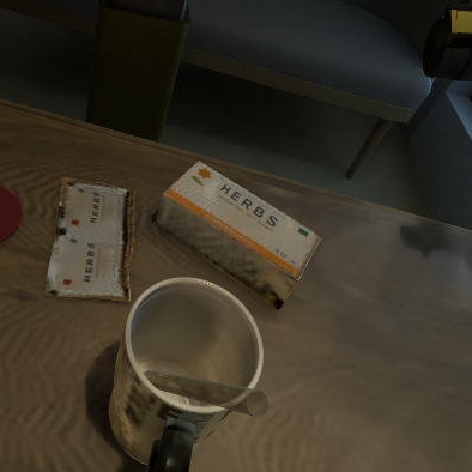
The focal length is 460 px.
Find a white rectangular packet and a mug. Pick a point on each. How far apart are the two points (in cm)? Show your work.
White rectangular packet: pixel (95, 236), depth ≈ 48.9 cm
Mug: pixel (159, 330), depth ≈ 36.2 cm
Gap in the image plane ≈ 9.1 cm
Depth gap = 48.9 - 36.2 = 12.7 cm
Distance = √(gap in the image plane² + depth gap²) = √(9.1² + 12.7²) = 15.6 cm
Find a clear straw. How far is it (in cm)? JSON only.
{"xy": [225, 399], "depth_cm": 24.6}
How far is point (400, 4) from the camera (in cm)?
184.0
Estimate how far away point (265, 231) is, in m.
0.48
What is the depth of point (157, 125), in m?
0.84
